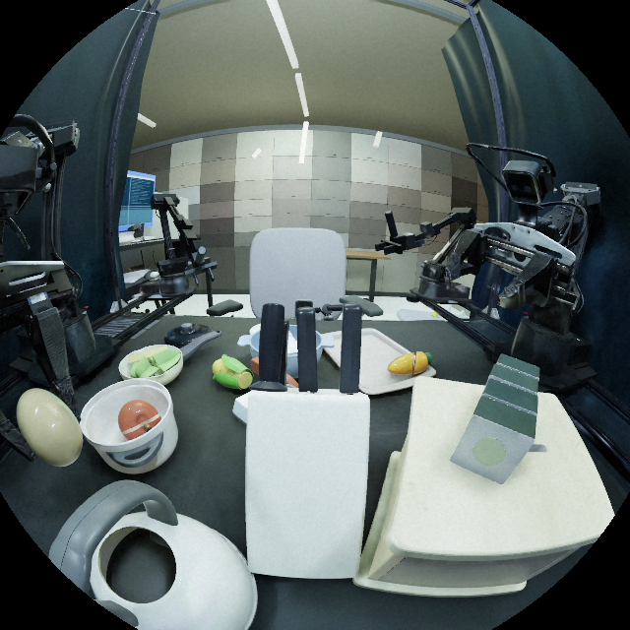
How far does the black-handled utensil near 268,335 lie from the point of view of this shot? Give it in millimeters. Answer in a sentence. The black-handled utensil near 268,335 appears at a camera distance of 147mm.
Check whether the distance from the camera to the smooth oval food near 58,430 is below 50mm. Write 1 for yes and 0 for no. 0
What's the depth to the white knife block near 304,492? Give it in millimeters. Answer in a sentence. The white knife block near 304,492 is at a depth of 116mm.
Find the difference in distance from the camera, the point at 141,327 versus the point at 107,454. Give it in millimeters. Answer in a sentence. From the camera, the point at 141,327 is more distant than the point at 107,454 by 384mm.
